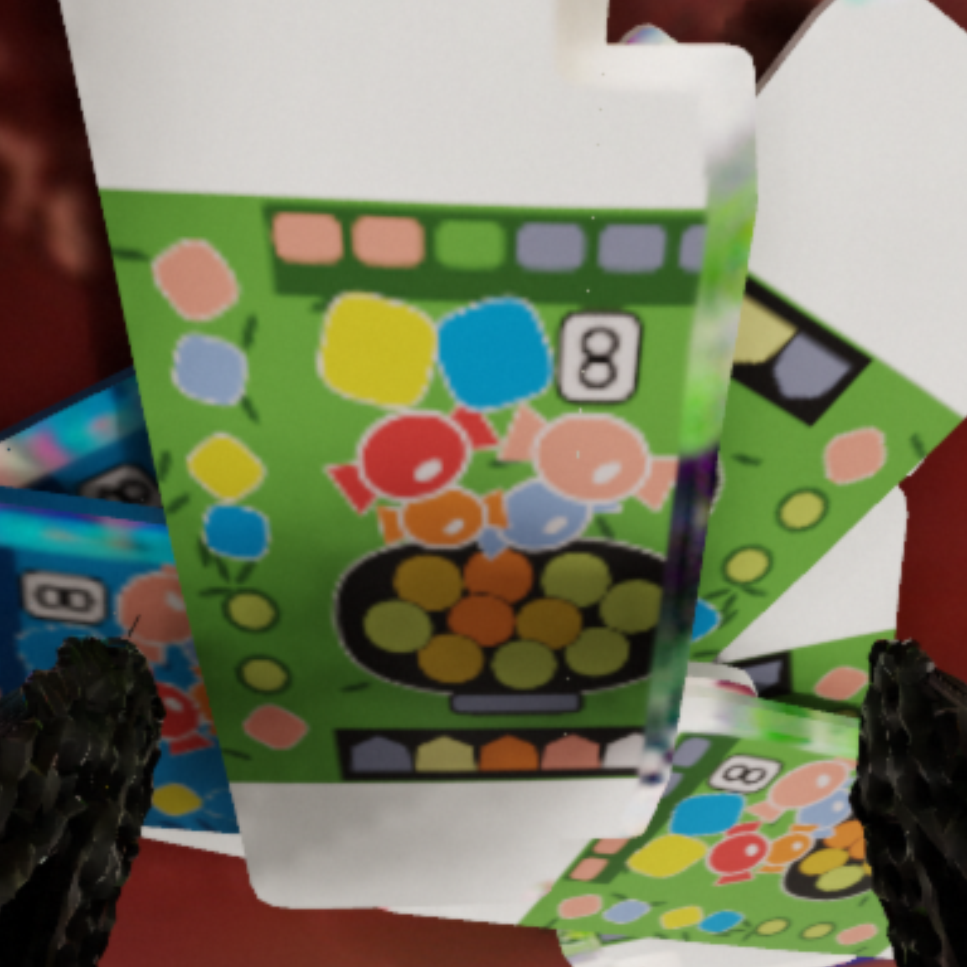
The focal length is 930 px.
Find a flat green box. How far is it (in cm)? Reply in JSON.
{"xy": [368, 94], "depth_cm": 8.1}
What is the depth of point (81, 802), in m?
0.085
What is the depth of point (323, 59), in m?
0.079
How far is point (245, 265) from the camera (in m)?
0.088
